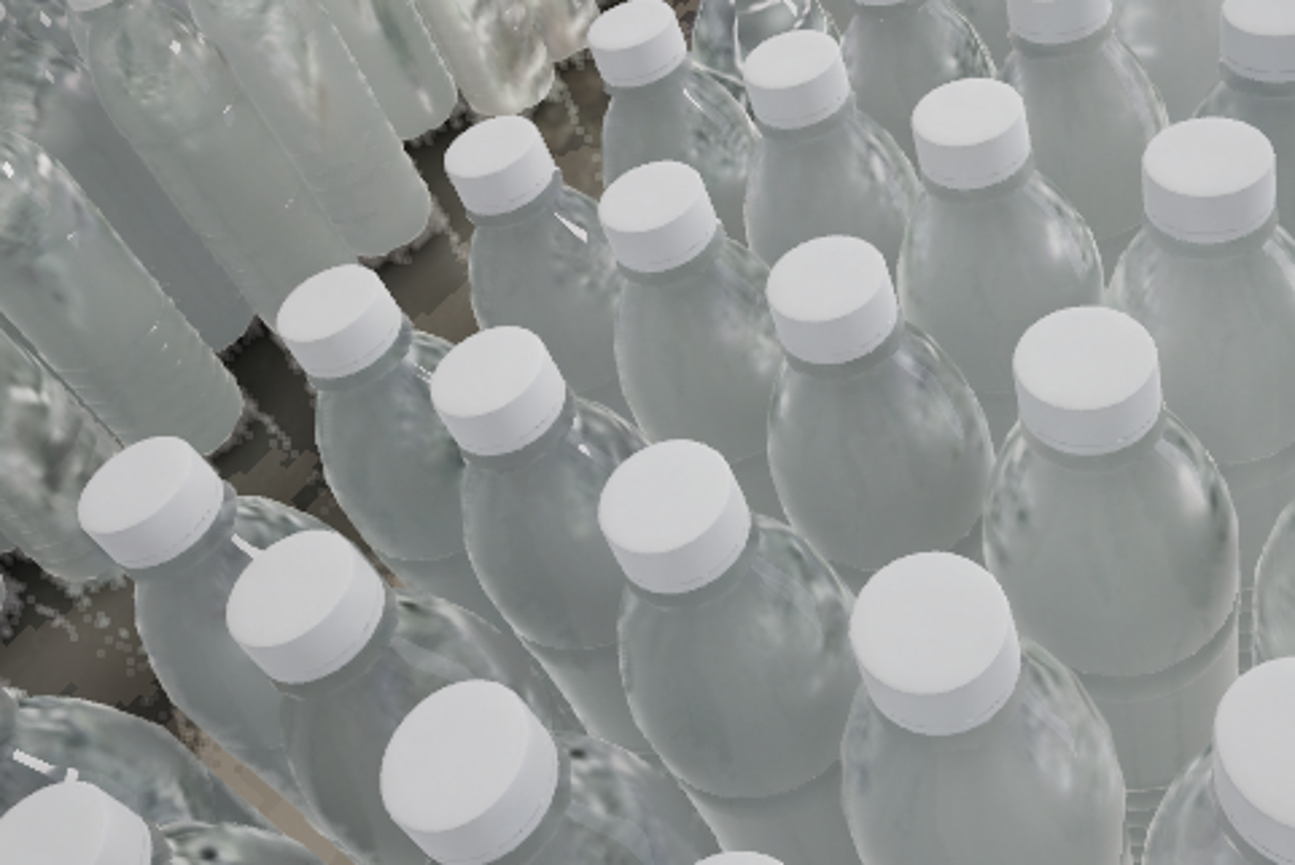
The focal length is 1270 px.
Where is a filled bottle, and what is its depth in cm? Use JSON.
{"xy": [1, 443], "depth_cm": 51.3}
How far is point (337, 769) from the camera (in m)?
0.268
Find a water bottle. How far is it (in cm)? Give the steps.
Pixel: (160, 87)
Opposite edges: (159, 185), (258, 110)
Size in pixels = √((258 − 159)² + (185 − 110)²) = 124 px
Real size ≈ 5.7 cm
Depth = focal length × real size ÷ size in pixels = 1270 × 5.7 ÷ 124 = 58.4 cm
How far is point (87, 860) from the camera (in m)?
0.225
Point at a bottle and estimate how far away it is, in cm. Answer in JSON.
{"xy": [943, 804], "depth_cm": 22.7}
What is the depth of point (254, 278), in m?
0.627
